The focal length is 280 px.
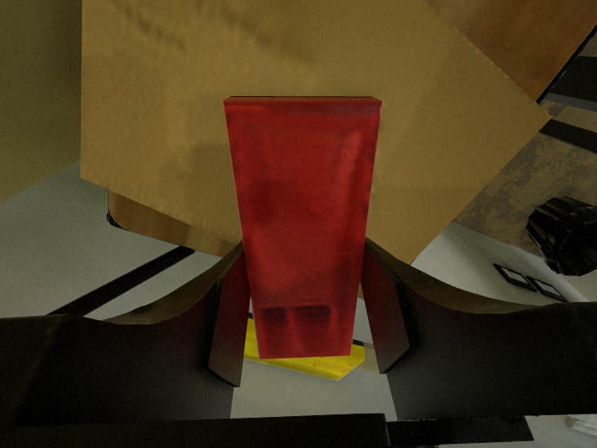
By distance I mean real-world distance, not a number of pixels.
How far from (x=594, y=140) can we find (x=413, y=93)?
2.947 feet

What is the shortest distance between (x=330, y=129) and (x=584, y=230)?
4.718 feet

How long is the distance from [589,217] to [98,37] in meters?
1.288

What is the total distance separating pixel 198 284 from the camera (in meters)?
0.095

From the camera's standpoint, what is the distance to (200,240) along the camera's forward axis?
0.282 metres

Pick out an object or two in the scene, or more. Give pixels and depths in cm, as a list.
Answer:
- red board eraser (307,178): 10.9 cm
- bin (585,247): 104.8 cm

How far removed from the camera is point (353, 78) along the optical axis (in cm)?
13.9

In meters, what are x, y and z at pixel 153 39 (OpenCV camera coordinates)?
(-0.067, -0.085, 0.131)

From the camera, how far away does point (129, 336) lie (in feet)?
0.160

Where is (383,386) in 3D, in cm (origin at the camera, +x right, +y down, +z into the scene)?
(11.0, 21.2, 35.7)

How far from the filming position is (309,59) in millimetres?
135

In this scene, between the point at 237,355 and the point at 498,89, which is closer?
the point at 237,355

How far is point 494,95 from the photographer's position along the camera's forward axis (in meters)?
0.143

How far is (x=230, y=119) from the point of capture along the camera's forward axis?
99 mm

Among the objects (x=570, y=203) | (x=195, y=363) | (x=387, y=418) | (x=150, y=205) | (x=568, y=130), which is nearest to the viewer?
(x=195, y=363)

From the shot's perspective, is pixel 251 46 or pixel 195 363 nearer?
pixel 195 363

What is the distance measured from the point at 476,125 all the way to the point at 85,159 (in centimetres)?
21.9

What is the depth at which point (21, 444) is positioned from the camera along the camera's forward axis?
1.11 inches
